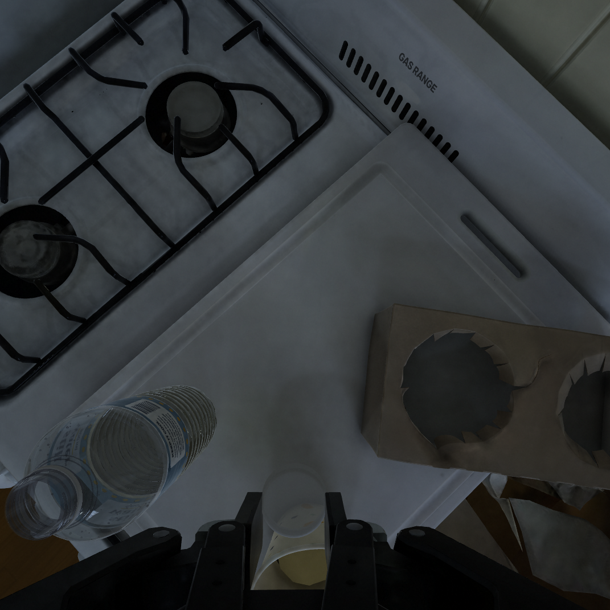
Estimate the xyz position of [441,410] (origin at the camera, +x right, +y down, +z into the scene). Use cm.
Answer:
(12.1, 9.4, 36.6)

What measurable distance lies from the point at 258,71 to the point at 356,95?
0.120 m

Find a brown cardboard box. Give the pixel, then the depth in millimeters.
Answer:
(552, 397), 291 millimeters

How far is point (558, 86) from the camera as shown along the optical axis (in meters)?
0.356

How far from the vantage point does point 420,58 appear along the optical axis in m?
0.362

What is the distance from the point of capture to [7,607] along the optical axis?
0.089m

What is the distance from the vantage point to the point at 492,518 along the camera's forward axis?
64.1cm

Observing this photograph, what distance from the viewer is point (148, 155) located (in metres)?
0.460

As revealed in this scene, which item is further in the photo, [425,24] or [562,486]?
[562,486]

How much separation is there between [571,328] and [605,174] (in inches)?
5.33

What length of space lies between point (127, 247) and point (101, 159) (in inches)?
4.11

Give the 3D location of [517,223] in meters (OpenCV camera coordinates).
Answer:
(0.204, -0.078, 0.396)

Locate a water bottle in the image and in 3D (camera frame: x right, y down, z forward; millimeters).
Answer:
(94,483), at (-93, 79, 182)

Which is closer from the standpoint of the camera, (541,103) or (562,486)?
(541,103)

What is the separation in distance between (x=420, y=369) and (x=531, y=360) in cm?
9.7

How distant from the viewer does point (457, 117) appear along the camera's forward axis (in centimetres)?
37.2

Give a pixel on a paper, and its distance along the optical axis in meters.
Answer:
(560, 555), 0.506 meters

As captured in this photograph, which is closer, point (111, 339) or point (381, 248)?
point (381, 248)

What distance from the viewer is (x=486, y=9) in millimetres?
354

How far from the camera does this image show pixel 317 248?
0.383 m
